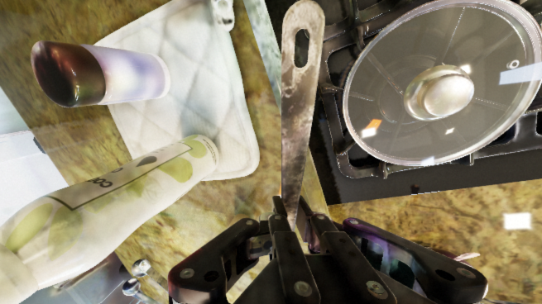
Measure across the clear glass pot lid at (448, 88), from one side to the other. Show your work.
Real size ~ 18.7 cm
Opposite edges: (410, 10), (479, 149)
Size in the image = sqrt((479 - 410)**2 + (149 - 10)**2) = 155 px
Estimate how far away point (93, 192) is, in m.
0.12
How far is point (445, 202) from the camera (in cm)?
34.6
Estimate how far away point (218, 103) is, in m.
0.21
